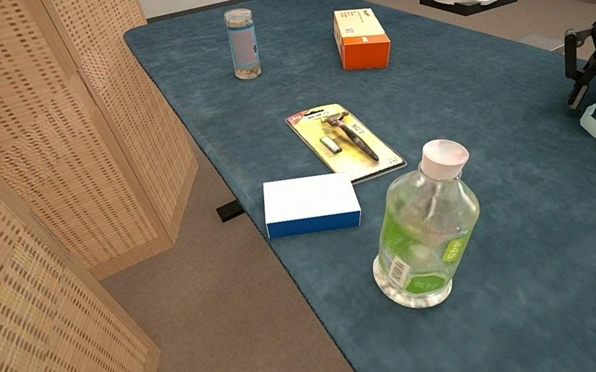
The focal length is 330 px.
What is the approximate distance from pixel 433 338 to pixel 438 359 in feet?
0.053

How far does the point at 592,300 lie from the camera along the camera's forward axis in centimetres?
28.3

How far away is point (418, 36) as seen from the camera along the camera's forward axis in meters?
0.775

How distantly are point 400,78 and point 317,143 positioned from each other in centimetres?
26.1

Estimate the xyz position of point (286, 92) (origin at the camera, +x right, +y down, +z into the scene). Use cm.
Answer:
(-2.2, -17.6, 61.3)

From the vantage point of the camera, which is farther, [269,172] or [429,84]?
[429,84]

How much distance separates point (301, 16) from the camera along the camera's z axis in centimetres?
96.0

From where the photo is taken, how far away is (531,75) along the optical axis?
1.943 feet

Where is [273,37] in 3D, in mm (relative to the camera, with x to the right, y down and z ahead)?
(-64, -384, 843)

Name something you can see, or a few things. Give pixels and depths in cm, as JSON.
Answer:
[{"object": "box", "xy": [365, 39], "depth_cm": 64.2}, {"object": "razor", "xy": [329, 127], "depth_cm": 50.7}, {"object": "clear plastic bottle", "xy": [446, 219], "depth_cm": 21.7}, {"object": "clear plastic jar", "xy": [243, 37], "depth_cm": 61.1}]

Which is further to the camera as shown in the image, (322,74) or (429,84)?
(322,74)

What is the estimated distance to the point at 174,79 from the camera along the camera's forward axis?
0.690m

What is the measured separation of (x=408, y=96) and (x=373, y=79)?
0.298 feet

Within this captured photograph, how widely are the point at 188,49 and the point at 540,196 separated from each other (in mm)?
799

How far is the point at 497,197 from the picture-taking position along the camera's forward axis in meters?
0.379

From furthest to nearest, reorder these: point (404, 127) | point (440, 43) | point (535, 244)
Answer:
point (440, 43)
point (404, 127)
point (535, 244)

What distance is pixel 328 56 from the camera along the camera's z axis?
0.723m

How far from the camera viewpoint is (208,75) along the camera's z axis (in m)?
0.693
